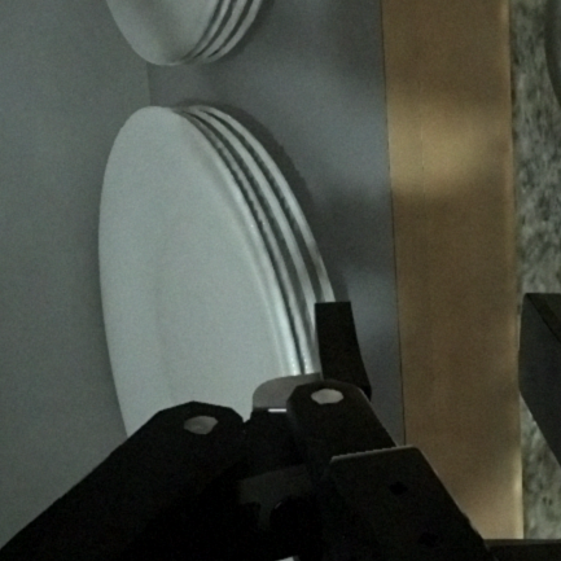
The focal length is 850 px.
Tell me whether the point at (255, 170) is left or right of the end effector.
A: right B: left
B

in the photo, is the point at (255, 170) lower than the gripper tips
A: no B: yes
A

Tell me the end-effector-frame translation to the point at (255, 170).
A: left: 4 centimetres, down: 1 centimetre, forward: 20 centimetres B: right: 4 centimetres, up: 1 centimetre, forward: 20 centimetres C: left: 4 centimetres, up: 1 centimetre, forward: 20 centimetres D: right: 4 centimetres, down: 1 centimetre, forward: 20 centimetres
A

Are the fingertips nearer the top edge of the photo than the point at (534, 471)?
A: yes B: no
A

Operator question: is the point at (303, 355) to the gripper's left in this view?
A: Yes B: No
A

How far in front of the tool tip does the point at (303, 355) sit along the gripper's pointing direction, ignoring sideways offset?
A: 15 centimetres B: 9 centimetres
A

